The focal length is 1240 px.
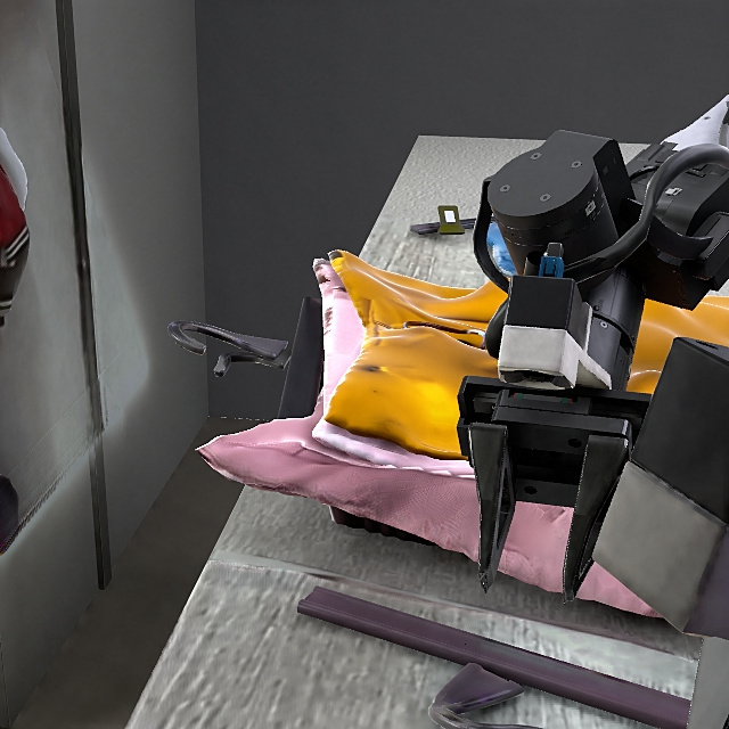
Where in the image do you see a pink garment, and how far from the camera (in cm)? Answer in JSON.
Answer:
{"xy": [447, 505], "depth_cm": 72.0}

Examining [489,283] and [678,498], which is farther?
[489,283]

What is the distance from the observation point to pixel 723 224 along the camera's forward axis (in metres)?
0.682

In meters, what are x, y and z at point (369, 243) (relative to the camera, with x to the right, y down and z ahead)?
(0.006, -0.138, 1.409)

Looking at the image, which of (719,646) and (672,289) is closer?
(719,646)

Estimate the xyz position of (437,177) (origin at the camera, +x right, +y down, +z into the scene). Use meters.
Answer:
(0.102, -0.261, 1.731)

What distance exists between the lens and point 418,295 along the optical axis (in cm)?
107.3

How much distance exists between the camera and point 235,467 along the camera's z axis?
746mm

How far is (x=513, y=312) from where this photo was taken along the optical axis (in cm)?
55.7

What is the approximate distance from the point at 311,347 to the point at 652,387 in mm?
252

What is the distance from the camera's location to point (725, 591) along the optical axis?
20.5 cm

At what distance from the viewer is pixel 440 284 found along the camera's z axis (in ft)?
4.159

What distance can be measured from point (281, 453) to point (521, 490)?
16.8 centimetres

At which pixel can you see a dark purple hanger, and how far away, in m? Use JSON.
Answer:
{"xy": [490, 671], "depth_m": 0.639}

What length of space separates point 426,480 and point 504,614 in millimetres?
91

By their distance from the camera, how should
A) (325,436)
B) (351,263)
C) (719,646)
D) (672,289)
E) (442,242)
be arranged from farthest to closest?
(442,242) > (351,263) > (325,436) > (672,289) > (719,646)

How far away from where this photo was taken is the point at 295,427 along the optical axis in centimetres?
77.2

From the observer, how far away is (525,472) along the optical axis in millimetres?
646

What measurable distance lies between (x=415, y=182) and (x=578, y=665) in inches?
44.63
